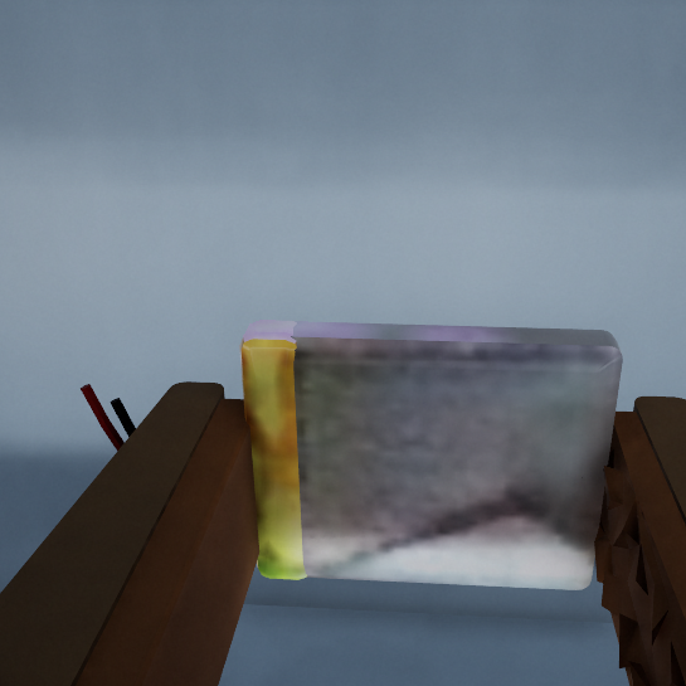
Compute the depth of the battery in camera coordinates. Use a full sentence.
In camera coordinates, the battery has a depth of 6.2 centimeters.
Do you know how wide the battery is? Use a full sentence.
The battery is roughly 2.7 centimeters across.
